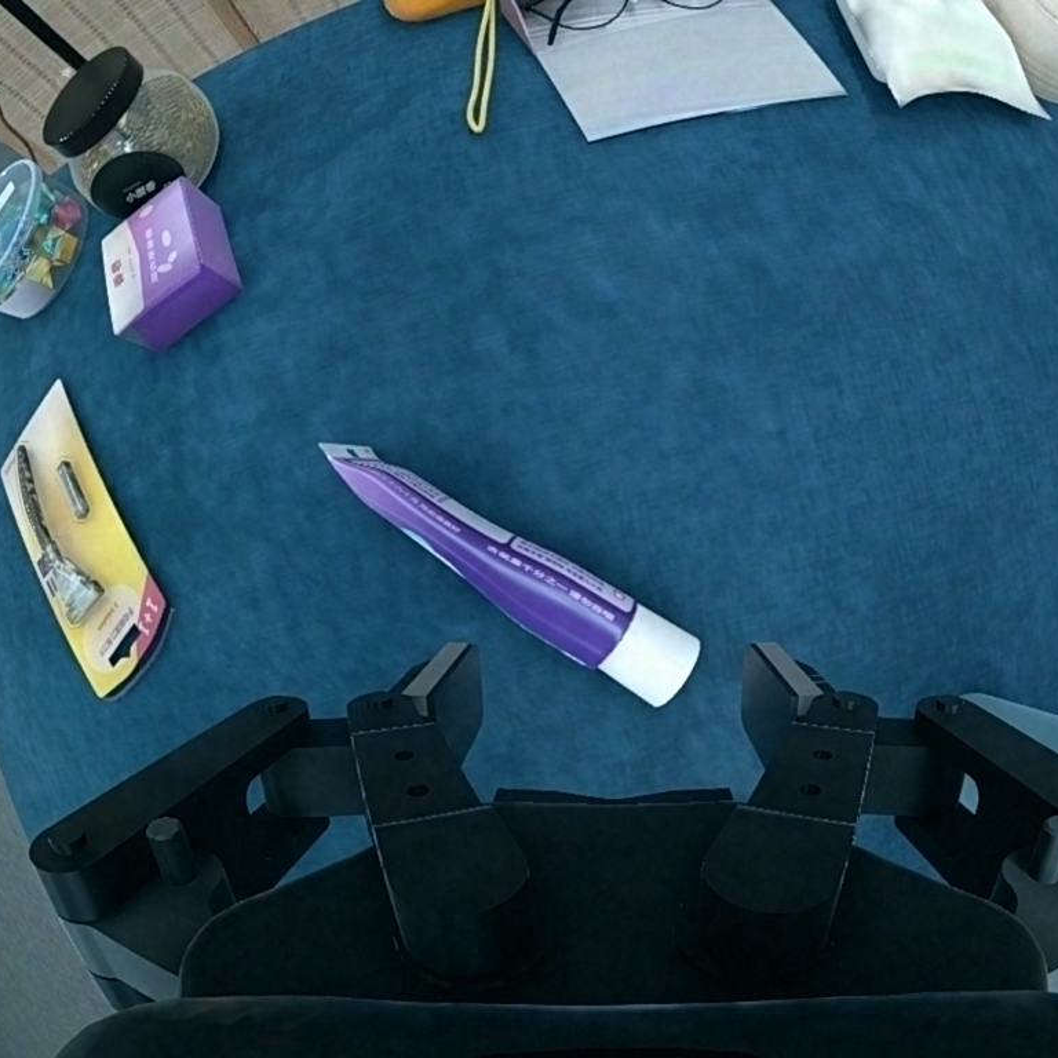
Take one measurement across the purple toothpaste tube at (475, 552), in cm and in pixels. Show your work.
Actual span ≈ 12.6 cm
Endpoints: (336, 470), (621, 639)
Span in the image = sqrt((621 - 336)^2 + (639 - 470)^2) = 331 px
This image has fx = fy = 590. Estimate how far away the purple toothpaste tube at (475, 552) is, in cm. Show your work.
Depth = focal length * actual span / span in the image = 590 * 12.6 / 331 = 22.5 cm
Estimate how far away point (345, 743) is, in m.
0.09
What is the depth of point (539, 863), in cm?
5.5
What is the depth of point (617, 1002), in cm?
3.6
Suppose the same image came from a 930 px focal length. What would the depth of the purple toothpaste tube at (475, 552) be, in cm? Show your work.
Depth = focal length * actual span / span in the image = 930 * 12.6 / 331 = 35.4 cm
